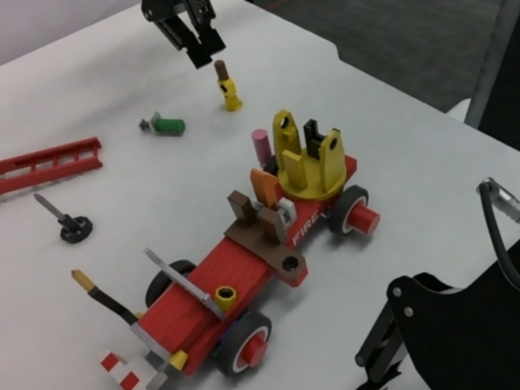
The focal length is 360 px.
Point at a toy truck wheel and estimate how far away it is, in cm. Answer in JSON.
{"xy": [244, 344], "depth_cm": 23.9}
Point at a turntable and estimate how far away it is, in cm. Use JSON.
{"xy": [323, 155], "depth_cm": 26.3}
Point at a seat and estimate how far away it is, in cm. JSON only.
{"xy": [254, 237], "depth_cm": 27.7}
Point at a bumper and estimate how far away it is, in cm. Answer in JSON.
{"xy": [140, 378], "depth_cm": 23.0}
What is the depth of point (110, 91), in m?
0.515
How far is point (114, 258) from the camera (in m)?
0.342
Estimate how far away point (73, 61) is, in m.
0.582
